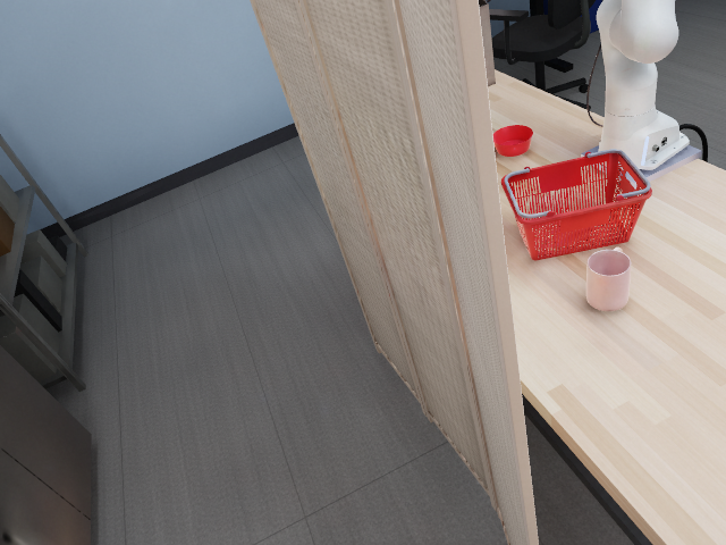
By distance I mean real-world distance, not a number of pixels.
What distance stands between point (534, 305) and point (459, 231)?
0.53m

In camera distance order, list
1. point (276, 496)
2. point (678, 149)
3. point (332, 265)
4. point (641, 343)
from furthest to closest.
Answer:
point (332, 265) > point (276, 496) > point (678, 149) > point (641, 343)

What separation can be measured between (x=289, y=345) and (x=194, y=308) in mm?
655

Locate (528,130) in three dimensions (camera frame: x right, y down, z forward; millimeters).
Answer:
(491, -424, 1633)

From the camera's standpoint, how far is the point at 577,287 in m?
1.18

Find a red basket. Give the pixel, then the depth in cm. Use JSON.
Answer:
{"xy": [573, 223], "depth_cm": 117.8}

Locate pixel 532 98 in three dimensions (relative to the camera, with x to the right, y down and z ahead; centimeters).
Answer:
(57.3, -58.9, 185.6)

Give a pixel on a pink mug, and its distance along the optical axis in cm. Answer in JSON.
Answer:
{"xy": [600, 276], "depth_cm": 105.5}

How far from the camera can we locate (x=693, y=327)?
3.393 feet

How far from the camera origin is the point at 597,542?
151.5 centimetres

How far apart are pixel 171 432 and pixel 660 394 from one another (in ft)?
6.00

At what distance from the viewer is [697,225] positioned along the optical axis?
122.8 cm

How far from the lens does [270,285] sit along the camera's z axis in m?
2.73

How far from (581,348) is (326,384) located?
1282 millimetres

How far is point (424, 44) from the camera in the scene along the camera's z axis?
1.912 ft

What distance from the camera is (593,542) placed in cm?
151.7

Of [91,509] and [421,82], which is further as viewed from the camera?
[91,509]

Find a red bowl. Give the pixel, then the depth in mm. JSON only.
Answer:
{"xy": [507, 142], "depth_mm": 1681}

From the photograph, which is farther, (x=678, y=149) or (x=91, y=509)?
(x=91, y=509)

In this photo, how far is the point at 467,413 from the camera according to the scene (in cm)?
141.8
